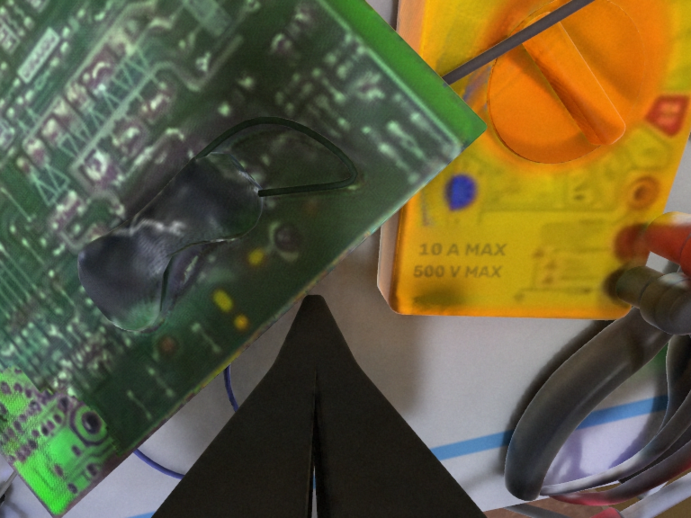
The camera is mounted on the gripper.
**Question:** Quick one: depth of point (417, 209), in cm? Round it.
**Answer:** It's about 10 cm away.

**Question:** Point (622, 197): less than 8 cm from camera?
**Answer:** no

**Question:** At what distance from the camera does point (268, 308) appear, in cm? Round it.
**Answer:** The depth is 9 cm.

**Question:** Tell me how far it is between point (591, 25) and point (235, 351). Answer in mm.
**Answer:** approx 114 mm

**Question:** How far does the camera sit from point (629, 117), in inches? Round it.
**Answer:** 4 in or so.

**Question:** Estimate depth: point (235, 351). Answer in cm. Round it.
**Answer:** Maybe 9 cm.

